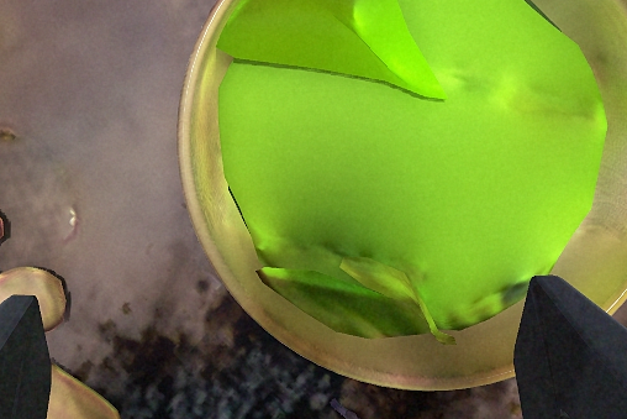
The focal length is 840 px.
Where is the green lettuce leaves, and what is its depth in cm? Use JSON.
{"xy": [368, 192], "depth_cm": 20.4}
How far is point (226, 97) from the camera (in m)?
0.207
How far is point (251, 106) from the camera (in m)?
0.205
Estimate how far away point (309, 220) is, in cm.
20.6
